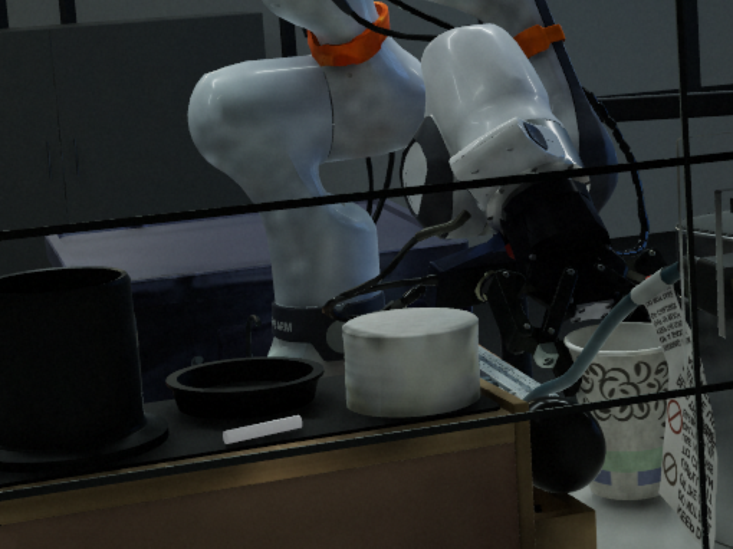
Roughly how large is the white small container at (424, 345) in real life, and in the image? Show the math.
Real size ≈ 6.1 cm
Edges: (345, 364), (478, 360)
Size in the image = √((478 - 345)² + (364 - 360)²) = 133 px
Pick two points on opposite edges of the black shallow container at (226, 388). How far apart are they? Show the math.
Real size ≈ 6.7 cm
Edges: (172, 393), (317, 382)
Size in the image = √((317 - 172)² + (393 - 382)²) = 145 px
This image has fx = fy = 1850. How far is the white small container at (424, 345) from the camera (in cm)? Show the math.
Distance from the camera = focal length × real size / size in the image = 1850 × 6.1 / 133 = 84.8 cm
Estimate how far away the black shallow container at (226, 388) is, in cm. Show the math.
Distance from the camera = focal length × real size / size in the image = 1850 × 6.7 / 145 = 85.5 cm
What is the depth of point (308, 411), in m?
0.85
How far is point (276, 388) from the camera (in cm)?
84.3
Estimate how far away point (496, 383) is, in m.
2.11
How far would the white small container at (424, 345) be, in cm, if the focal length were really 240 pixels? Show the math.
Distance from the camera = focal length × real size / size in the image = 240 × 6.1 / 133 = 11.0 cm
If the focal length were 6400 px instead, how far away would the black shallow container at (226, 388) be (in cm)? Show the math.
Distance from the camera = focal length × real size / size in the image = 6400 × 6.7 / 145 = 295.7 cm
